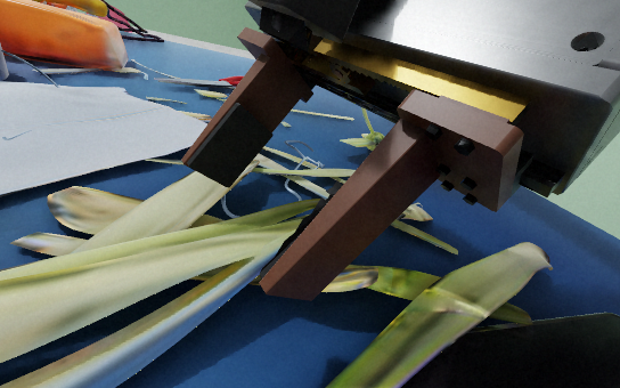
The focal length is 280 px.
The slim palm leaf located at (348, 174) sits 0.247 metres from the camera.
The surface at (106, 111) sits 0.233 metres from the camera.
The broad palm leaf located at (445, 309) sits 0.123 metres from the camera.
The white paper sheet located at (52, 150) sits 0.174 metres from the camera.
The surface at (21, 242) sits 0.115 metres from the camera.
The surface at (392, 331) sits 0.110 metres from the camera.
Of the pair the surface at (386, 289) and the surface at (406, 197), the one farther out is the surface at (386, 289).
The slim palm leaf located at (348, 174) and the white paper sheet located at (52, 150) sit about 0.211 metres from each other.
